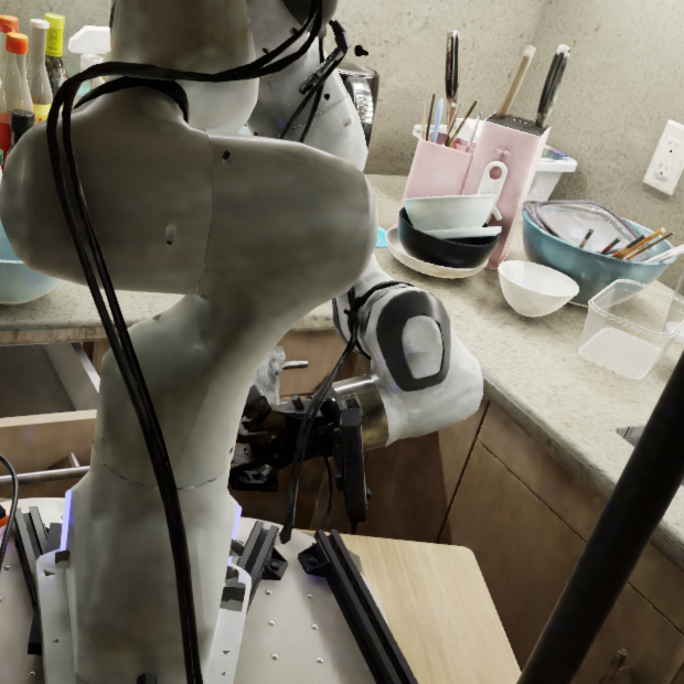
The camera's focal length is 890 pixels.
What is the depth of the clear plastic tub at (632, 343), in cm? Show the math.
Actual span ≈ 13.7 cm
Edges: (588, 309), (670, 346)
Apparent span = √((670 − 588)² + (346 − 309)²) = 90 px
Depth = focal length × actual span / apparent span = 890 × 13.7 / 90 = 135.5 cm
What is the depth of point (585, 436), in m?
1.12
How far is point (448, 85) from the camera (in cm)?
156.8
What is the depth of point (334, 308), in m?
1.11
